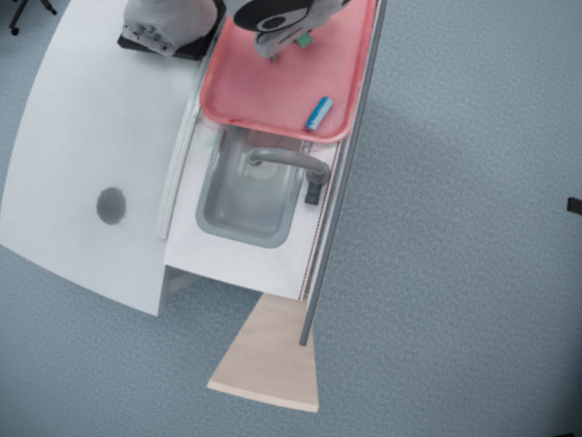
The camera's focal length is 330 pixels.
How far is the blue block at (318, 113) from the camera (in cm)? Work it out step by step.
True size ≈ 7.2 cm
Endpoints: (308, 129), (329, 98)
Size in pixels = √((329 − 308)² + (129 − 98)²) = 37 px
Depth = focal length × true size ÷ size in pixels = 330 × 7.2 ÷ 37 = 64.2 cm
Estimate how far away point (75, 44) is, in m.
0.66
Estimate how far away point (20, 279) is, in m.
1.29
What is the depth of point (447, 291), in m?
1.33
